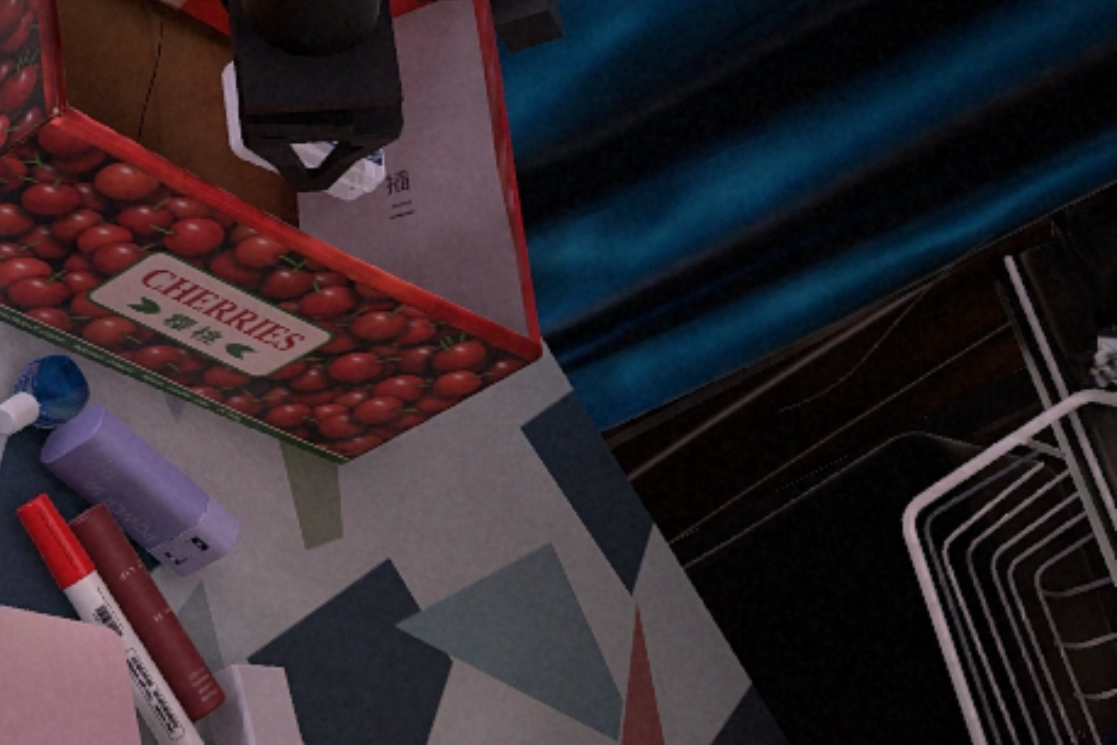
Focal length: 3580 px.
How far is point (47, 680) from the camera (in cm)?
137.9
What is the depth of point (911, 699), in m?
2.060
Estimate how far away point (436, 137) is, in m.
1.650
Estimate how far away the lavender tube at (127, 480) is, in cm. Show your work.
True size ≈ 8.7 cm
Endpoints: (61, 425), (219, 557)
Apparent size = √((219 - 61)² + (557 - 425)²) = 206 px
Depth = focal length × true size / apparent size = 3580 × 8.7 / 206 = 151.2 cm
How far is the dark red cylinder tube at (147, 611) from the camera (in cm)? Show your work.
True size ≈ 9.7 cm
Endpoints: (84, 511), (211, 712)
Apparent size = √((211 - 84)² + (712 - 511)²) = 238 px
Depth = focal length × true size / apparent size = 3580 × 9.7 / 238 = 145.9 cm
